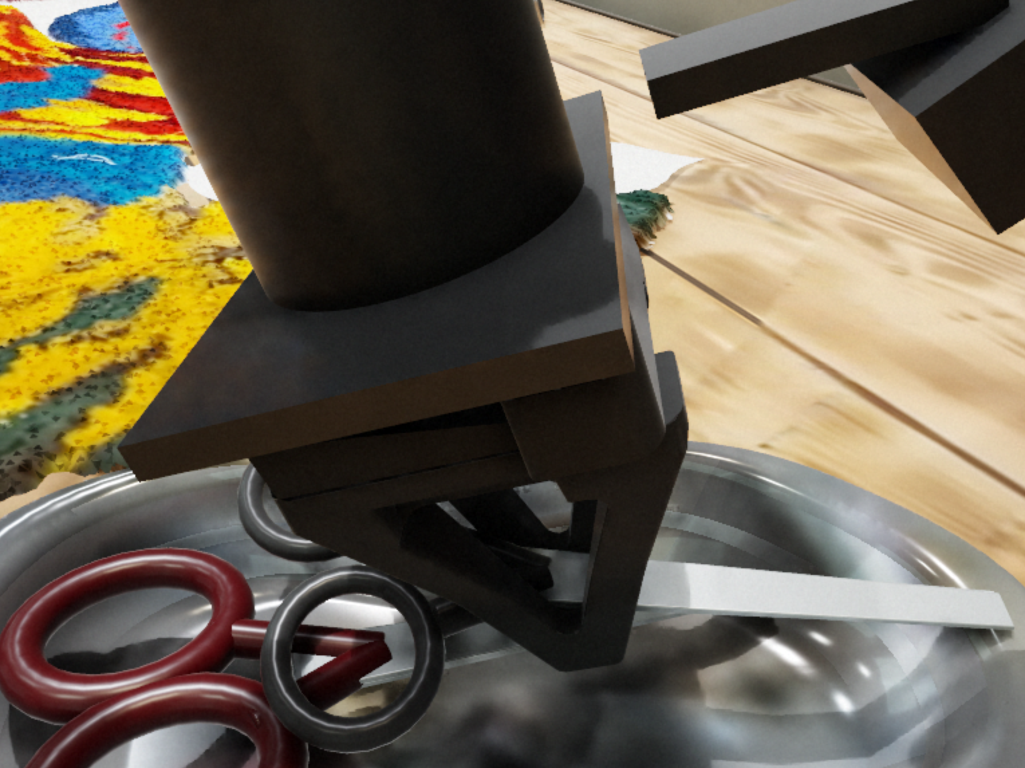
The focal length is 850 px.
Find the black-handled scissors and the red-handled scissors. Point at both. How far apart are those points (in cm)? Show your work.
Black-handled scissors: pixel (407, 713), depth: about 15.6 cm
Red-handled scissors: pixel (86, 736), depth: about 15.4 cm
Gap across the image: about 5.8 cm
Depth gap = 15.6 - 15.4 = 0.2 cm
Distance = sqrt(gap across the image^2 + depth gap^2) = sqrt(5.8^2 + 0.2^2) = 5.8 cm
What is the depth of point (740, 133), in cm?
57.1
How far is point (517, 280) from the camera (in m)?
0.112
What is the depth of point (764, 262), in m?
0.401
